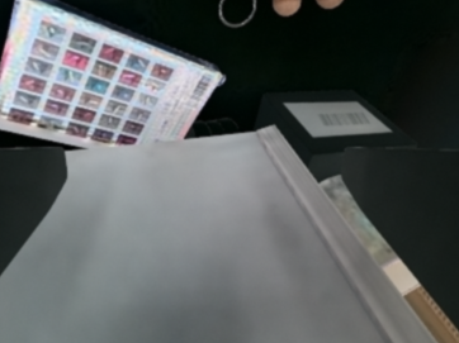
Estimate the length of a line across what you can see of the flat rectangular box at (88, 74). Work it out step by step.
Physical size ≈ 14.6 cm
Endpoints: (2, 55), (206, 101)
Apparent size = √((206 − 2)² + (101 − 55)²) = 209 px
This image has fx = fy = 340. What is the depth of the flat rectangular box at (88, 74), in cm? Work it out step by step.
Distance from the camera = focal length × physical size / apparent size = 340 × 14.6 / 209 = 23.8 cm
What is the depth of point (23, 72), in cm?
22.4
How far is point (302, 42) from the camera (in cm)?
29.1
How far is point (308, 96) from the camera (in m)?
0.318
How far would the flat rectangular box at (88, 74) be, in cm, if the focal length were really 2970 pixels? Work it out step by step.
Distance from the camera = focal length × physical size / apparent size = 2970 × 14.6 / 209 = 207.5 cm
